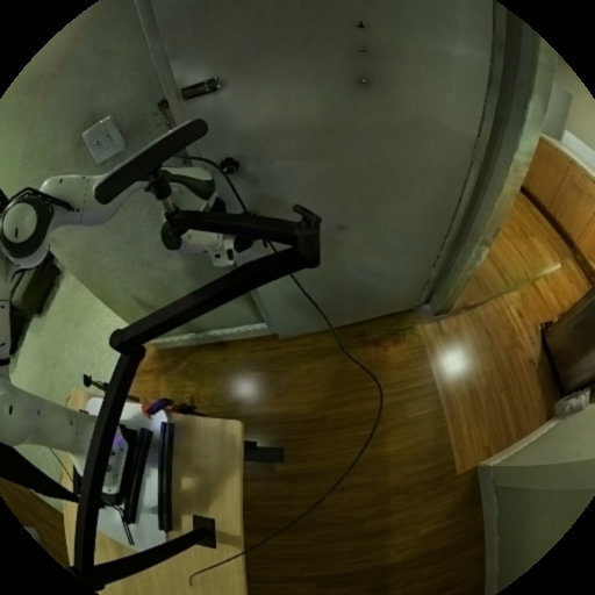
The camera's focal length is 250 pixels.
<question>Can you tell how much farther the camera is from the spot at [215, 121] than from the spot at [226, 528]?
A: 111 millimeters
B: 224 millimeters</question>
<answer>A</answer>
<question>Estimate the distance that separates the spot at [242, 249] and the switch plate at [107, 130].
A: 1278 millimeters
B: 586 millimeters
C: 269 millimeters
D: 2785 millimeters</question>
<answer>B</answer>
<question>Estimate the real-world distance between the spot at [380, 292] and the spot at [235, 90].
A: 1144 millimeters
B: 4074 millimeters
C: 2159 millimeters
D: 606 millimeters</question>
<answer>A</answer>
